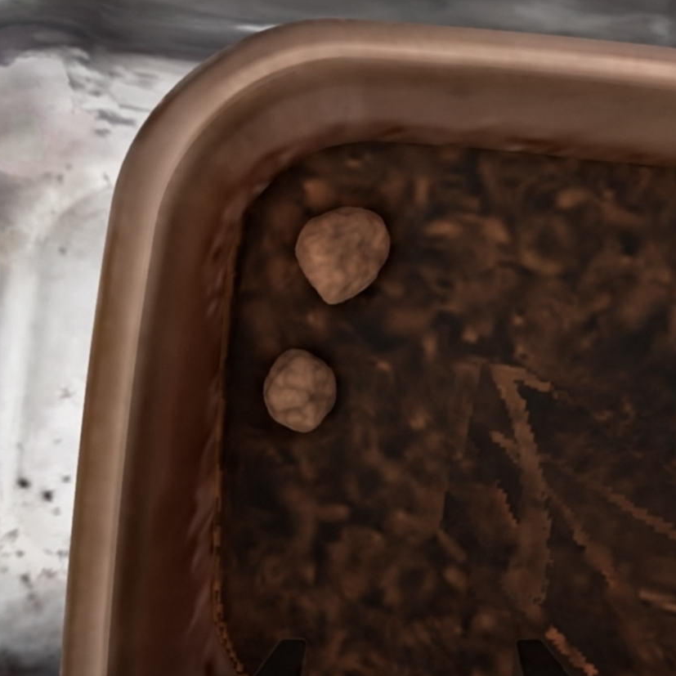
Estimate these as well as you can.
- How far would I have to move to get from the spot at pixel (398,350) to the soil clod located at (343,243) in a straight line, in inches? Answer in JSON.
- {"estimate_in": 1.4}
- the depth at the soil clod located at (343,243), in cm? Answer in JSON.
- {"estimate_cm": 24.0}
